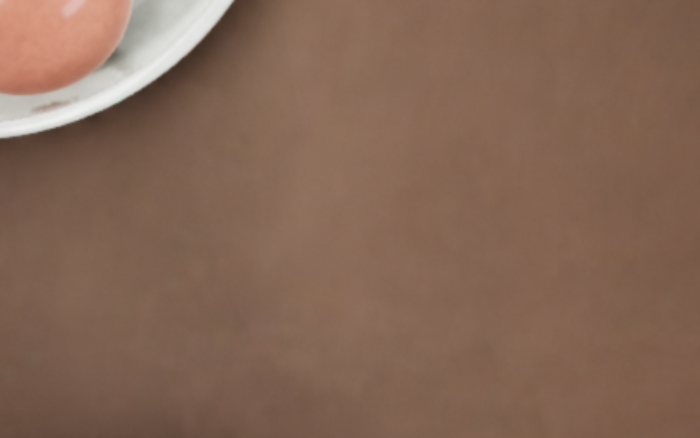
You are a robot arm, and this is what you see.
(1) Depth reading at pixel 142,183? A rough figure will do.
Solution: In camera coordinates, pixel 142,183 has a depth of 25 cm.
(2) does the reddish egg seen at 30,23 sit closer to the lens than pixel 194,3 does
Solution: yes
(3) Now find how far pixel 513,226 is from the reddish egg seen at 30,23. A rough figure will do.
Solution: From the reddish egg seen at 30,23 to pixel 513,226 it is 11 cm.
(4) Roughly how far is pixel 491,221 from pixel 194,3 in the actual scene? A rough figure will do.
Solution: The Euclidean distance from pixel 491,221 to pixel 194,3 measures 8 cm.
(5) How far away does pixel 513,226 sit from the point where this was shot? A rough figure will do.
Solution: The z-distance from the camera to pixel 513,226 is 25 cm.
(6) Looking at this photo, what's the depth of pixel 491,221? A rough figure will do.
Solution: The depth of pixel 491,221 is 25 cm.
